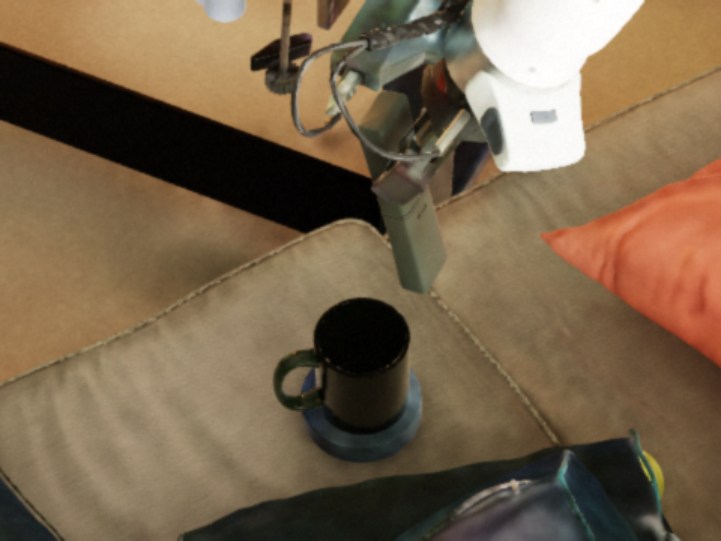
[INFO] estimated depth of the blue tape roll at pixel (325, 433): 157 cm
[INFO] the spot at pixel (36, 224) depth (from camera): 232 cm
[INFO] depth at the black mug at pixel (362, 335): 158 cm
[INFO] lens-to-spot at pixel (356, 486) distance: 145 cm
[INFO] the spot at pixel (62, 136) z-depth: 239 cm
[INFO] depth to the spot at pixel (424, 233): 144 cm
[INFO] the spot at pixel (323, 217) camera range: 225 cm
